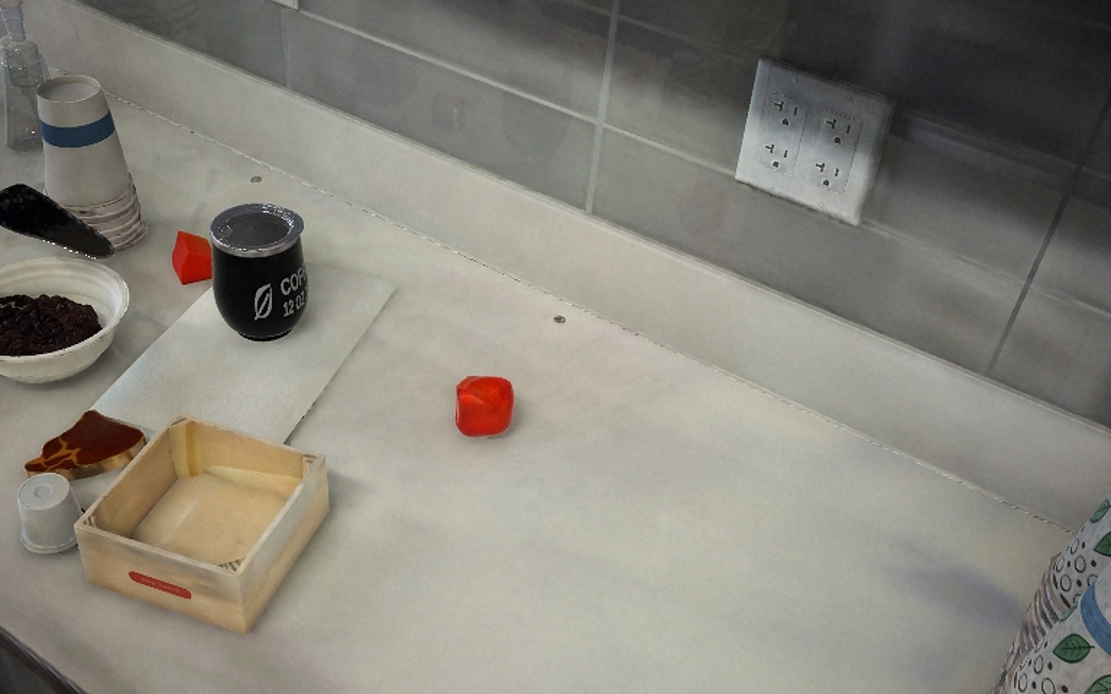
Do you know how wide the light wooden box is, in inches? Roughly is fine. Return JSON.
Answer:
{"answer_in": 6}
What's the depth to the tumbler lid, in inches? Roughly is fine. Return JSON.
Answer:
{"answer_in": 40}
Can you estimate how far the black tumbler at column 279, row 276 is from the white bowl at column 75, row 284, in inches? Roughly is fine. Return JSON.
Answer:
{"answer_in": 8}
